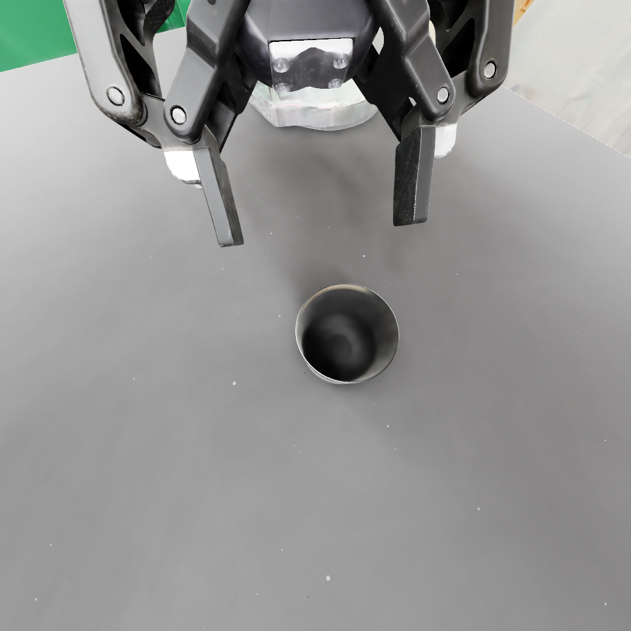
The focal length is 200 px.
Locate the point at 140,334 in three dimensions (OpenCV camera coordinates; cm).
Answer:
(-13.9, 1.5, 15.9)

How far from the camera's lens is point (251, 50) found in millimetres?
71

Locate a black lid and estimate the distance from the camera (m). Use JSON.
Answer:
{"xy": [363, 322], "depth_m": 0.145}

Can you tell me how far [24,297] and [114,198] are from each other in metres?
0.120

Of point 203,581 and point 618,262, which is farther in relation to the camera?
point 618,262

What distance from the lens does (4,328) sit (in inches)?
6.34

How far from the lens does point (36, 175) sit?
0.224 meters

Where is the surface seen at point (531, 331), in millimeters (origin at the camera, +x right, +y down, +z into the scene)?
(170, 12, 157)

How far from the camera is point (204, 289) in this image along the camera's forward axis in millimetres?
172

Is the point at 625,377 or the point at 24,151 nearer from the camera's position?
the point at 625,377

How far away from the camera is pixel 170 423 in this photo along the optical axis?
0.137 meters

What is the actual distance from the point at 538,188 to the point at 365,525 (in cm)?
34.3

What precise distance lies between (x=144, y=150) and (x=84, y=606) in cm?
38.4

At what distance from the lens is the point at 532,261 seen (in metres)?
0.179

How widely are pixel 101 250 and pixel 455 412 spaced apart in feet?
1.071

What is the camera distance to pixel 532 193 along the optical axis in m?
0.208

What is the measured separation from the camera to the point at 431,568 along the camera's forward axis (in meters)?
0.111

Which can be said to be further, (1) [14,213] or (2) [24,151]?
(2) [24,151]
